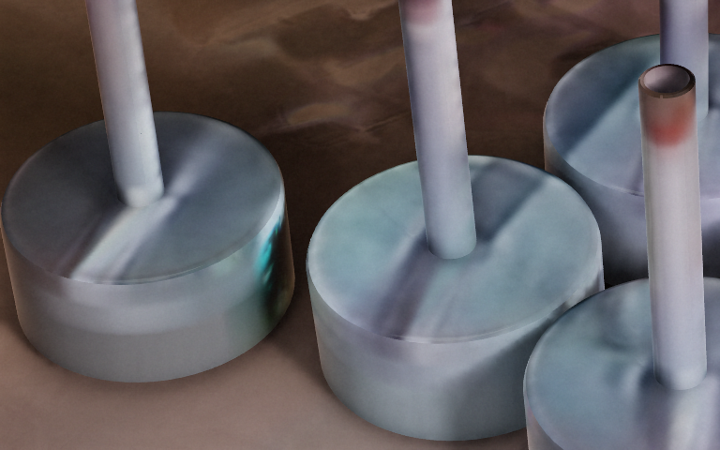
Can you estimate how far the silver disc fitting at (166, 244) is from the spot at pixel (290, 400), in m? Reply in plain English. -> From the spot at pixel (290, 400) to the silver disc fitting at (166, 244) it is 0.041 m.
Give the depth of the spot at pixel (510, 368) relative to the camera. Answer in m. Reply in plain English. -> In this image, the depth of the spot at pixel (510, 368) is roughly 0.575 m.
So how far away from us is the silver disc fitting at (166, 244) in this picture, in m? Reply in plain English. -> The picture puts the silver disc fitting at (166, 244) at a depth of 0.598 m.
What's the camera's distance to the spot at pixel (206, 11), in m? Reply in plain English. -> The spot at pixel (206, 11) appears at a camera distance of 0.707 m.
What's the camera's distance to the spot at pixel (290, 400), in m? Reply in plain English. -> The estimated depth of the spot at pixel (290, 400) from the camera is 0.601 m.
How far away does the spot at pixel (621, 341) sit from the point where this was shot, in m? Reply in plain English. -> In this image, the depth of the spot at pixel (621, 341) is roughly 0.563 m.
